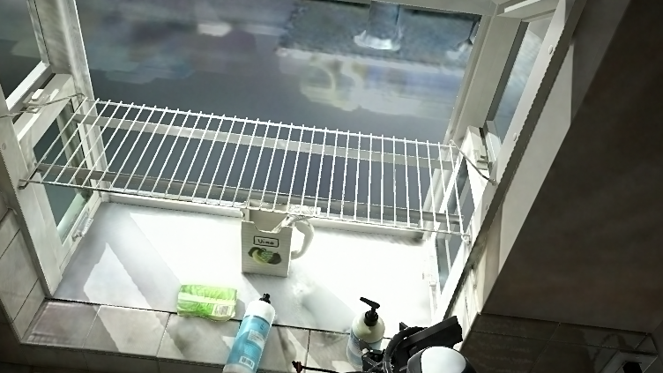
<question>What is the depth separation between the spot at [448, 370] and the spot at [243, 347], the farther of the two?</question>
<answer>about 14.1 in</answer>
<question>Could you estimate how far the green packet located at [202, 298] is from the camera?</question>
<answer>about 49.2 in</answer>
<question>is the camera less than 30 in away from the spot at [249, 362]
True or false?</question>
<answer>false</answer>
<question>How far does the green packet located at [202, 298] sit from the blue-labelled bottle located at [262, 313]?</question>
<answer>about 6.1 in</answer>
<question>Can you estimate how far the spot at [249, 362] is from the spot at [243, 347]?</question>
<answer>about 1.3 in</answer>
